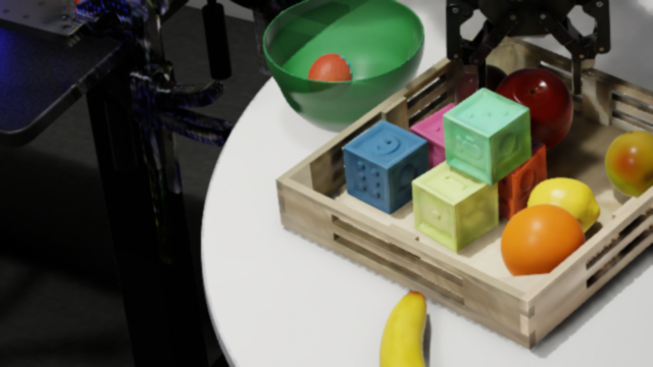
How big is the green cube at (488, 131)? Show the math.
Actual span ≈ 7.5 cm
Edge pixels: (468, 175), (505, 97)
Span in pixels = √((505 − 468)² + (175 − 97)²) = 86 px
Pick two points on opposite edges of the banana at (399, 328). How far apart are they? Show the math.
Actual span ≈ 3.3 cm
Edge pixels: (383, 328), (424, 329)
Span in pixels = √((424 − 383)² + (329 − 328)²) = 41 px
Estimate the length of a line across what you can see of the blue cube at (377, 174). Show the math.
Actual span ≈ 7.5 cm
Edge pixels: (364, 202), (401, 128)
Span in pixels = √((401 − 364)² + (202 − 128)²) = 83 px
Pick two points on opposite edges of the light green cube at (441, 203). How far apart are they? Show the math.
Actual span ≈ 8.3 cm
Edge pixels: (412, 191), (497, 226)
Span in pixels = √((497 − 412)² + (226 − 191)²) = 92 px
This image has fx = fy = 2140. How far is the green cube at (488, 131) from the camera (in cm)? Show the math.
Depth = focal length × actual span ÷ span in pixels = 2140 × 7.5 ÷ 86 = 186.6 cm
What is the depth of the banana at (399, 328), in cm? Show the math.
Depth = focal length × actual span ÷ span in pixels = 2140 × 3.3 ÷ 41 = 172.2 cm
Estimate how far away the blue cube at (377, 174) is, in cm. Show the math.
Depth = focal length × actual span ÷ span in pixels = 2140 × 7.5 ÷ 83 = 193.4 cm
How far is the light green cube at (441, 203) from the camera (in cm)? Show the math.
Depth = focal length × actual span ÷ span in pixels = 2140 × 8.3 ÷ 92 = 193.1 cm
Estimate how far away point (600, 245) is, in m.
1.78
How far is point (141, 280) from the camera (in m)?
2.47
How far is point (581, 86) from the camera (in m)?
1.92
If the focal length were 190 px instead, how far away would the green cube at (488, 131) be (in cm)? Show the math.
Depth = focal length × actual span ÷ span in pixels = 190 × 7.5 ÷ 86 = 16.6 cm
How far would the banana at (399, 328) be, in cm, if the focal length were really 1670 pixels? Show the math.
Depth = focal length × actual span ÷ span in pixels = 1670 × 3.3 ÷ 41 = 134.4 cm
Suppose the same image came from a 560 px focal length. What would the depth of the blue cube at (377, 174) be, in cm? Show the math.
Depth = focal length × actual span ÷ span in pixels = 560 × 7.5 ÷ 83 = 50.6 cm
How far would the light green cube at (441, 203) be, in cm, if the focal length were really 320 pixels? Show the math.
Depth = focal length × actual span ÷ span in pixels = 320 × 8.3 ÷ 92 = 28.9 cm
